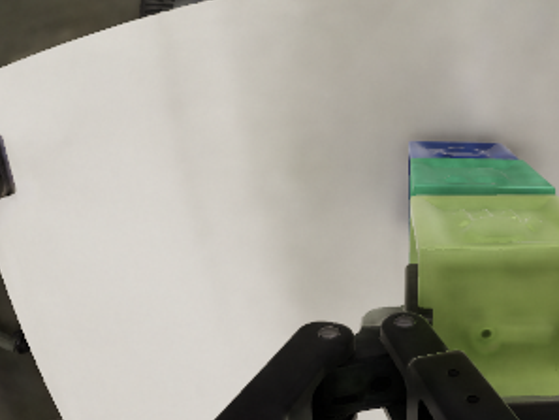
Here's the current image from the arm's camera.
Question: Tell me how far into the scene pixel (x=424, y=307) sits, measured from the camera. [m] Answer in JSON.
Answer: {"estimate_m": 0.129}

Question: Of pixel (x=456, y=330) and pixel (x=255, y=300), which one is farther from the camera? Answer in JSON.
Answer: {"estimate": "pixel (x=255, y=300)"}

Question: camera to pixel (x=2, y=132) distance pls
[m] Answer in JSON.
Answer: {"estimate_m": 0.343}

Question: Distance between pixel (x=424, y=307) and pixel (x=2, y=132) please
[m] Answer in JSON.
Answer: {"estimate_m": 0.333}

Question: If I'm looking through this camera, how far away is pixel (x=377, y=313) in m? Answer in JSON.
Answer: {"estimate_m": 0.135}

Question: distance camera pixel (x=98, y=198)
[m] Answer in JSON.
Answer: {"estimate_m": 0.339}

Question: How far away does pixel (x=238, y=296) sit from the point where this was shot in m? Answer in JSON.
Answer: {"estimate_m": 0.336}

Question: Estimate how far pixel (x=255, y=300) lies from pixel (x=456, y=330) in the physical scene. [m] Answer in JSON.
Answer: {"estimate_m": 0.214}

